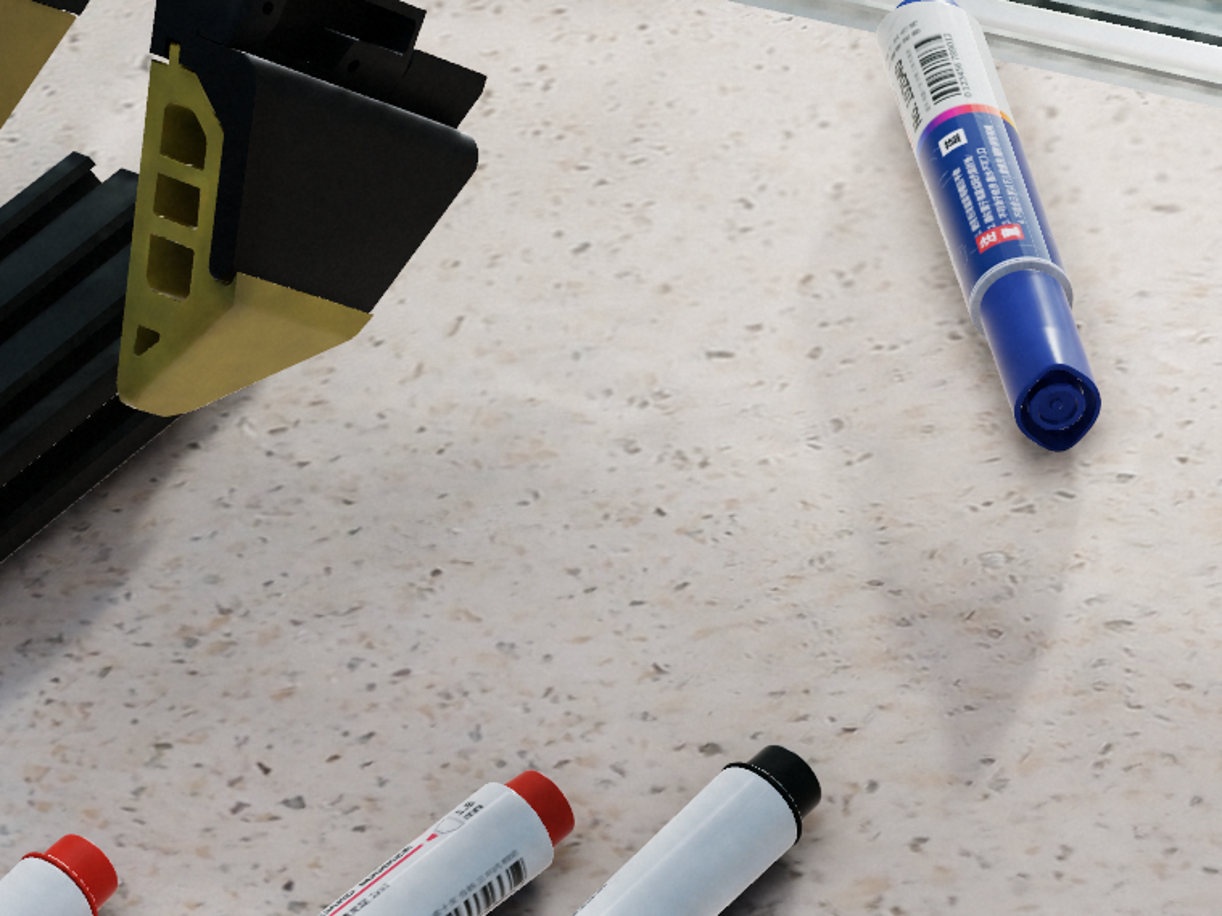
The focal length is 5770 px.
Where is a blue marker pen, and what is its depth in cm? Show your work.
Position in the image: (944, 134)
Edge pixels: (922, 176), (1020, 142)
Span in the image = √((1020 - 922)² + (176 - 142)²) = 104 px
True span ≈ 1.9 cm
Distance from the camera = focal length × true span / span in the image = 5770 × 1.9 / 104 = 105.4 cm
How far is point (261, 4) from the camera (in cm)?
93.8
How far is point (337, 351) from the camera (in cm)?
107.1
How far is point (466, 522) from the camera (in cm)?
102.0
